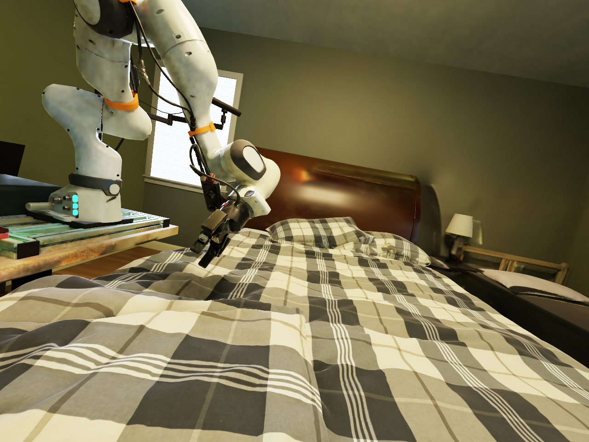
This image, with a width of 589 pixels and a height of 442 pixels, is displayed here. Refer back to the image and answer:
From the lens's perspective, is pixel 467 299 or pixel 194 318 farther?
pixel 467 299

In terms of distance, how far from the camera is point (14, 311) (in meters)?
0.36

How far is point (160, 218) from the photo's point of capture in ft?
3.19

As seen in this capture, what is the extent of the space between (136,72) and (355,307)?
1009 millimetres

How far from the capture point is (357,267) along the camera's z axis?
47.89 inches

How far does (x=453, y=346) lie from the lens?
64.0 cm

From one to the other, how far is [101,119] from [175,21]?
1.330ft

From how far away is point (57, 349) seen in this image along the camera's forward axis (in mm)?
301

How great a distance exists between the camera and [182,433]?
0.25 meters

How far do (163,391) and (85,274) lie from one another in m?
2.15

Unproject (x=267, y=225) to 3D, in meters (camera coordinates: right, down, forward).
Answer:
(-0.245, 0.040, 2.005)

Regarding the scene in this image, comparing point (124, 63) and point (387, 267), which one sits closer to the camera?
point (124, 63)

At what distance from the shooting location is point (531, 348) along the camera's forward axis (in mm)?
683

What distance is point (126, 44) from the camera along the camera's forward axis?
0.56m

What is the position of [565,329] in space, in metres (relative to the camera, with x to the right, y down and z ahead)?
(1.417, 0.570, 1.152)

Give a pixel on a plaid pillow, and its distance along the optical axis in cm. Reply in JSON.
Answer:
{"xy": [279, 231], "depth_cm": 158.5}

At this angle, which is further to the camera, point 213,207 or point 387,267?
point 387,267

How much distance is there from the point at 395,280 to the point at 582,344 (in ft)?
3.12
